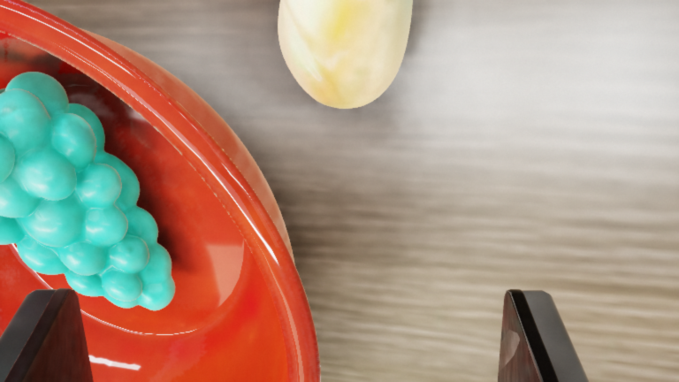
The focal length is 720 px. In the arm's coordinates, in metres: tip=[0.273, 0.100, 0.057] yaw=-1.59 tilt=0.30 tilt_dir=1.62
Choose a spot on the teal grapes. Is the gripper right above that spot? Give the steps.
Teal grapes: at (108, 255)
Spot straight below the gripper: (399, 135)
Gap right in the picture ≈ -0.073 m
Gap up in the picture ≈ -0.032 m
Picture right, in the arm's axes = (cos(yaw), sin(yaw)) = (cos(-1.59), sin(-1.59)) = (-0.019, -1.000)
Picture up, in the arm's axes = (-sin(yaw), cos(yaw)) = (1.000, -0.019)
Move = gap right * picture right + gap up * picture up = -0.073 * (-0.019, -1.000) + (-0.032) * (1.000, -0.019) = (-0.031, 0.074) m
New position = tip + move = (0.273, 0.100) + (-0.031, 0.074) = (0.242, 0.174) m
Distance to move = sqrt((-0.031)^2 + 0.074^2) = 0.080 m
Lined up (within 0.02 m)? 0.080 >= 0.02, so no
